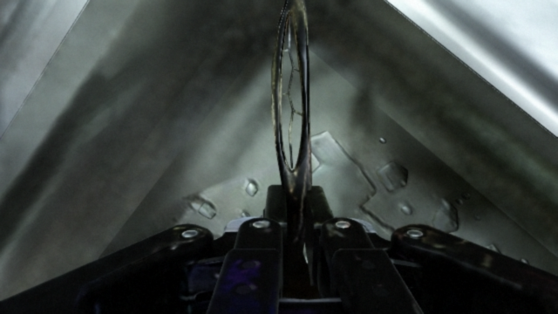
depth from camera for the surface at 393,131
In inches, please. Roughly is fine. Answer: Roughly 10 inches.
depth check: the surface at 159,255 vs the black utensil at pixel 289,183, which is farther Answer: The black utensil at pixel 289,183.
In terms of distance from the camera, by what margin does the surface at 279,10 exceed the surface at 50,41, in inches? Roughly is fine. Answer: Roughly 4 inches.
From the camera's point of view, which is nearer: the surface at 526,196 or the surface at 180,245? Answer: The surface at 180,245.
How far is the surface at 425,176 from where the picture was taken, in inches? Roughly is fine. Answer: Roughly 10 inches.
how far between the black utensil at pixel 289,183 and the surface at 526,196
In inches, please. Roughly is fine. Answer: Roughly 6 inches.
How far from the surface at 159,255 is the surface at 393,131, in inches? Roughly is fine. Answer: Roughly 7 inches.
